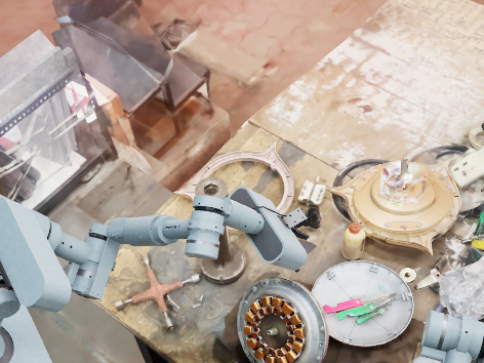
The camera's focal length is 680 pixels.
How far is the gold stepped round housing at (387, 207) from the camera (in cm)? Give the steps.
Actual span ≈ 23.7 cm
Edge pixels: (346, 207), (460, 207)
Span in pixels = 460 − 346 = 114 px
Depth = focal length × actual span ÷ span in pixels = 680 × 23.7 ÷ 114 = 141.4 cm
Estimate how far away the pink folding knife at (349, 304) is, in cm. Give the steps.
Actual span ≈ 11.7 cm
Edge pixels: (325, 309), (381, 298)
Span in pixels = √((381 − 325)² + (309 − 298)²) = 57 px
Depth = focal length × actual span ÷ span in pixels = 680 × 11.7 ÷ 57 = 139.6 cm
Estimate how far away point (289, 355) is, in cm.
129.7
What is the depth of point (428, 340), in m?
0.895
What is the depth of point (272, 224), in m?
1.145
